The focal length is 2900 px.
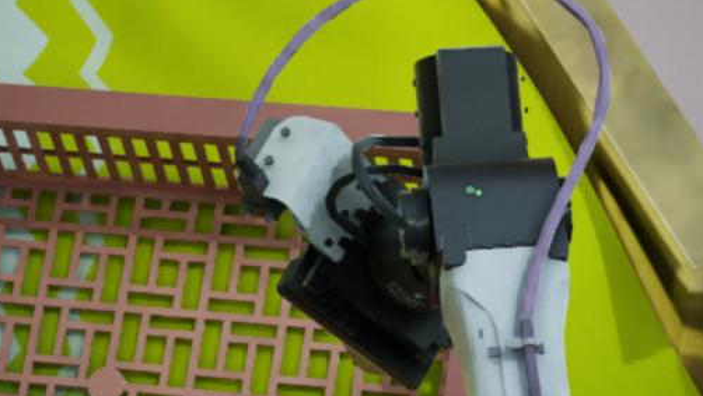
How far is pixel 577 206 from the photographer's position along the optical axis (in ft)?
6.51

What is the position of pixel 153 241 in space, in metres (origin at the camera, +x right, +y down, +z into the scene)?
(-0.133, 0.029, 1.955)

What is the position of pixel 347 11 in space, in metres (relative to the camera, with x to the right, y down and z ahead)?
(-0.003, -0.134, 2.090)

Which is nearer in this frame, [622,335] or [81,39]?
[622,335]

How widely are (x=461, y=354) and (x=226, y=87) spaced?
667 mm

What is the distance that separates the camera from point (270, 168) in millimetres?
1611

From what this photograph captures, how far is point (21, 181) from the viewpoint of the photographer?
6.491 feet

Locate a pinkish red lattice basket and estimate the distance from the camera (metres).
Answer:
(126,123), 1.900 metres

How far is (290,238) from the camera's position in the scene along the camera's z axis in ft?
6.37

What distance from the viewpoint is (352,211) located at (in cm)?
162.8

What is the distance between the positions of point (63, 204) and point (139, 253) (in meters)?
0.06

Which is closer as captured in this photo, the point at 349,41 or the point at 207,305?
the point at 207,305

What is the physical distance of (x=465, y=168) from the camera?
1.48 meters

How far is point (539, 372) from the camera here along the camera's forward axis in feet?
4.64

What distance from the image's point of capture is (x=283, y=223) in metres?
1.95

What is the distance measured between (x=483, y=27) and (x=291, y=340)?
0.29 metres

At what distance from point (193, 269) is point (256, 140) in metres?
0.33

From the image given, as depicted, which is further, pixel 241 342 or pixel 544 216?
pixel 241 342
